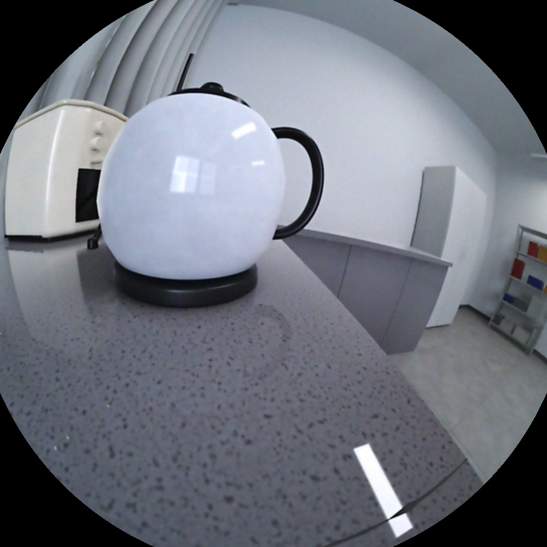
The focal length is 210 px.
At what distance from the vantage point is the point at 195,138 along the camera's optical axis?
9.0 cm

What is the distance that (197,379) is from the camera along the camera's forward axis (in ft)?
0.255

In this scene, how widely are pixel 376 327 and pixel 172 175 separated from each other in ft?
4.812

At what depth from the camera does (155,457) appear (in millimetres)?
39

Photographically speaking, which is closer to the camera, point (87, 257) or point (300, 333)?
point (300, 333)

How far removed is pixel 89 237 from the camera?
0.268m

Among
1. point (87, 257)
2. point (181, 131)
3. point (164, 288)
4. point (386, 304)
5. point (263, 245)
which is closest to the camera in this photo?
point (181, 131)

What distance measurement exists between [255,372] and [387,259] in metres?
1.236

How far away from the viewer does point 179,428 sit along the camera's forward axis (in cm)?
5.3

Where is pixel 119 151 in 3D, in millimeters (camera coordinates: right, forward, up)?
(-94, 85, 74)

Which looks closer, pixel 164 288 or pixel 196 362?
pixel 196 362

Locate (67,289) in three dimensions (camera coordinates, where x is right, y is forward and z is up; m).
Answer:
(-0.173, 0.110, -0.013)

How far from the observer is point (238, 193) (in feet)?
0.365

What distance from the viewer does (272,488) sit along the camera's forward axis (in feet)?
0.124

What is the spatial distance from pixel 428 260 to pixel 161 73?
77.61 inches

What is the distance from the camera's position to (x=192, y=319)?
0.121 meters

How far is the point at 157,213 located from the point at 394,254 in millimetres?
1285
